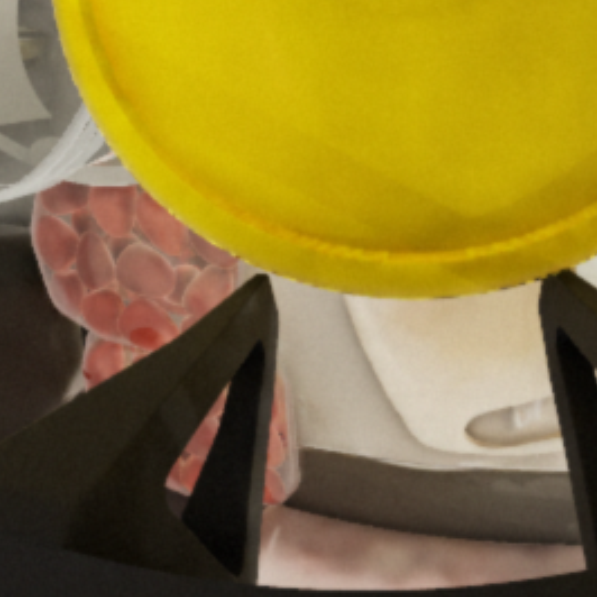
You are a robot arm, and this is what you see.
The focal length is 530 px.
distance from camera to the surface at (x=160, y=104)? In centimeters, please. Reply in plain English.
Answer: Depth: 10.7 centimetres.
At what distance from the camera does the yellow lid located at (x=387, y=63) appear? In centimeters, please. Reply in plain English.
Answer: 9.1 centimetres from the camera.
What's the depth to the surface at (x=519, y=472)? In centimeters, please. Reply in plain English.
Answer: 35.3 centimetres from the camera.
From the camera, how far is the surface at (x=281, y=256)? In centimeters, please. Reply in plain English.
Answer: Looks like 10.9 centimetres.
How far from the yellow lid located at (x=387, y=63) is the surface at (x=479, y=483)? In centimeters, please. Reply in plain English.
Answer: roughly 34.8 centimetres
What's the z-distance of the surface at (x=384, y=411) from the camera? In centimeters, please. Reply in plain English.
Answer: About 36.2 centimetres from the camera.
what depth is the surface at (x=479, y=483) at
In centimeters, please. Reply in plain English.
Answer: 36.4 centimetres, roughly.
